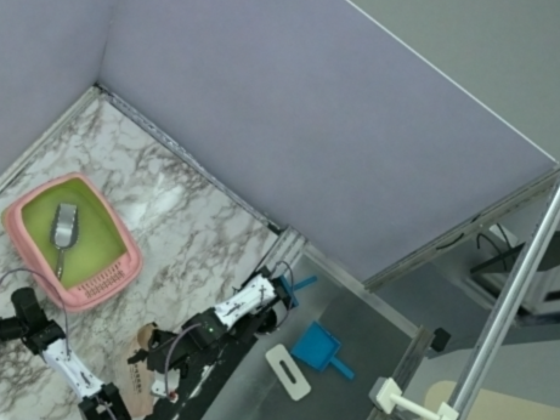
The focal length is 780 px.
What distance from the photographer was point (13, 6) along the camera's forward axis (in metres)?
1.521

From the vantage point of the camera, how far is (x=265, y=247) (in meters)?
2.388

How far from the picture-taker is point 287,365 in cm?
227.0

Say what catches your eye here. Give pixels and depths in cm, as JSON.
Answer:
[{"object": "blue dustpan", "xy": [310, 347], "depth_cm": 231.8}, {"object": "white slotted plate", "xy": [290, 389], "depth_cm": 224.7}]

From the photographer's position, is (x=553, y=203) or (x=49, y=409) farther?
(x=49, y=409)

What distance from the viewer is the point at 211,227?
2350mm

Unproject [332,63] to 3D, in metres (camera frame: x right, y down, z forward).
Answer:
(0.117, -0.330, 1.782)

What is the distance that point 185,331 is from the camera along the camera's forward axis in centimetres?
166.7

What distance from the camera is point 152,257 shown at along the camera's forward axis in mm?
2252

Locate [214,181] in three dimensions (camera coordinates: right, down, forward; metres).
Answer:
(-0.205, -0.089, 2.421)

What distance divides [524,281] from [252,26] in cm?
85.0

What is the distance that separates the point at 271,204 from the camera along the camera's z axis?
240.3 centimetres

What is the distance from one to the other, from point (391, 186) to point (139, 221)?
75.5 cm

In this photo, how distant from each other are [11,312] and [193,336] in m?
0.649

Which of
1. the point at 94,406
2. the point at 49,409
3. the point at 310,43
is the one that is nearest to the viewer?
the point at 94,406

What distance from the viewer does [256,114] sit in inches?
82.35

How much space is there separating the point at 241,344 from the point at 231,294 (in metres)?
0.151

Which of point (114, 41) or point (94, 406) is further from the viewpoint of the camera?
point (114, 41)
